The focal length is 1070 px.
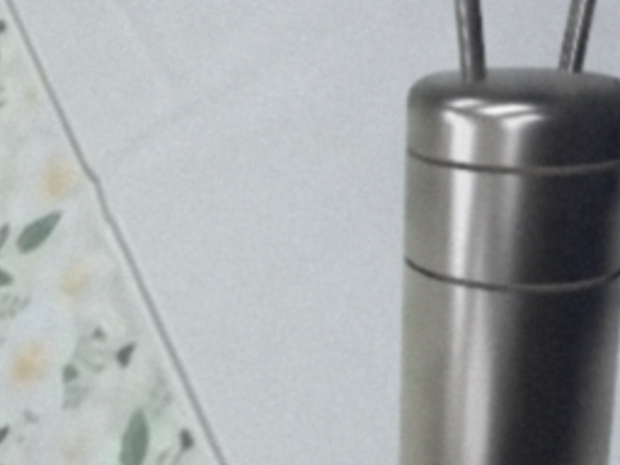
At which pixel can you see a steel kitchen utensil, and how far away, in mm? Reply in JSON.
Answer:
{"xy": [507, 178], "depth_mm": 65}

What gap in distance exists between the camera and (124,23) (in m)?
0.468

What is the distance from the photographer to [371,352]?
36.2 cm

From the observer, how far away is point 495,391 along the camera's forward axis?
6.9cm

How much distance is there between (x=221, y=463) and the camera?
0.369 meters

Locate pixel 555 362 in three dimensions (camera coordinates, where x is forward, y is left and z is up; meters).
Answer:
(0.068, -0.016, -0.008)

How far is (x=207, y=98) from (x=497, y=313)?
1.228 ft

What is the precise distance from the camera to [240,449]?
0.369 metres

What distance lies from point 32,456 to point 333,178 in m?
0.154

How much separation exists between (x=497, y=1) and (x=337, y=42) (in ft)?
0.206

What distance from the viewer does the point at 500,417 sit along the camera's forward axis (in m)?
0.069

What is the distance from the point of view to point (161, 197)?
0.424m

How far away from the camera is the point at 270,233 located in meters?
0.397

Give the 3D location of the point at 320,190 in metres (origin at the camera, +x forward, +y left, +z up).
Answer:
(0.395, -0.004, 0.015)

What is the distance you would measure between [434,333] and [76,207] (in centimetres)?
38.4
